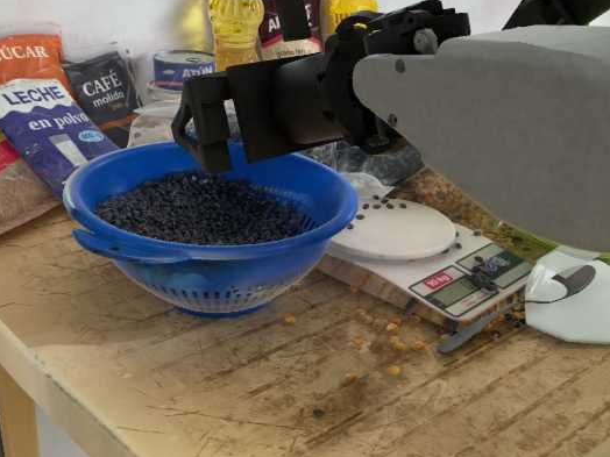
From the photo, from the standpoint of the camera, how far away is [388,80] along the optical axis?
0.423 m

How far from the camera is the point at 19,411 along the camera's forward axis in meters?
1.047

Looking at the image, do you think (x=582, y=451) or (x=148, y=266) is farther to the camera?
(x=148, y=266)

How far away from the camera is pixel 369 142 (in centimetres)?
49.5

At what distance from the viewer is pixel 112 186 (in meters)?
0.766

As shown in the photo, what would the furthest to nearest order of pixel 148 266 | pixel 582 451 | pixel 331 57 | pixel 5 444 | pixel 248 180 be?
pixel 5 444
pixel 248 180
pixel 148 266
pixel 582 451
pixel 331 57

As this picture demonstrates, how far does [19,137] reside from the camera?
2.904 feet

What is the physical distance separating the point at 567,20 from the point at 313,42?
50.8 cm

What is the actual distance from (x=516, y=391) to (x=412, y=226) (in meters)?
0.248

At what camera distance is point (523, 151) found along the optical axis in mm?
369

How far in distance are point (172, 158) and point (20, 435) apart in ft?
1.590

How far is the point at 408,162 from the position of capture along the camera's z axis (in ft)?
2.953

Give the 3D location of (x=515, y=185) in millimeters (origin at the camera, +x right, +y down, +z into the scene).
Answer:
(101, -21, 378)

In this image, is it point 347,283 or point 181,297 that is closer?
point 181,297

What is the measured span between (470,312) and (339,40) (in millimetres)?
326

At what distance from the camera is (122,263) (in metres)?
0.666

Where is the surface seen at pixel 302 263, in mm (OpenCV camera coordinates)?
(-2, 30, 677)
